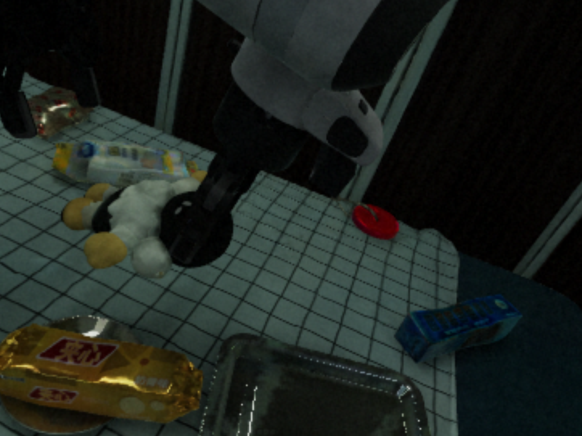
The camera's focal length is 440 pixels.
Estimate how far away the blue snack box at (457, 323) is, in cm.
62.6
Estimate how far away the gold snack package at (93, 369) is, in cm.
38.6
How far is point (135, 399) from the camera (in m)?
0.385
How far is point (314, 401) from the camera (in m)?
0.490
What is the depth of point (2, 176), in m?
0.640
